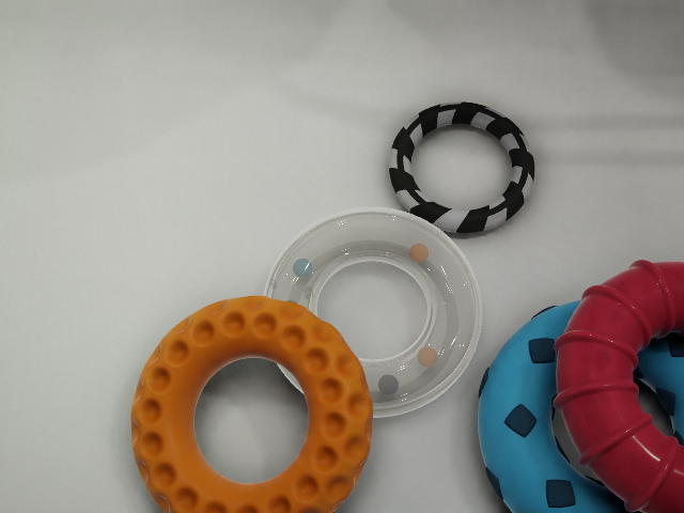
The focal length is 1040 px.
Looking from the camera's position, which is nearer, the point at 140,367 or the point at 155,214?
the point at 140,367

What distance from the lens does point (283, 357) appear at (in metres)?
0.360

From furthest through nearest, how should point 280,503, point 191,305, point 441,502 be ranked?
point 191,305
point 441,502
point 280,503

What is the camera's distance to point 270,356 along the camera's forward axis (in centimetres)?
36.4

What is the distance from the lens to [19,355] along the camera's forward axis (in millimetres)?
402

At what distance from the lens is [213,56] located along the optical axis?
45.7cm

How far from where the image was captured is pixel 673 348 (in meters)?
0.371

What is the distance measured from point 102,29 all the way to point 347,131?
122 mm

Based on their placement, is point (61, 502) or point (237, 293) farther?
point (237, 293)

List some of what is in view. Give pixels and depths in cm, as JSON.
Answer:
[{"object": "red ring", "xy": [597, 403], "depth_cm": 33.2}, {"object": "orange ring", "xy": [201, 492], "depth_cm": 35.6}, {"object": "clear ring", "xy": [451, 356], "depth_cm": 37.9}]

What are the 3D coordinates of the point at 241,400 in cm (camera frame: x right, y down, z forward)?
(-3.8, 5.5, 39.4)

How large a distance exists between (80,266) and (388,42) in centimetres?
16.6

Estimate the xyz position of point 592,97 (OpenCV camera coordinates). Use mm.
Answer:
(108, -69, 448)

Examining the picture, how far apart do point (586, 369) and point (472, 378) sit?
0.067 meters

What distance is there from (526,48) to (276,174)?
0.126 meters

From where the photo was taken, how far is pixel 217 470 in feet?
1.258

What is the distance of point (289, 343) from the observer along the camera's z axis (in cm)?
36.0

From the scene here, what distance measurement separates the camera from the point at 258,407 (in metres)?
0.393
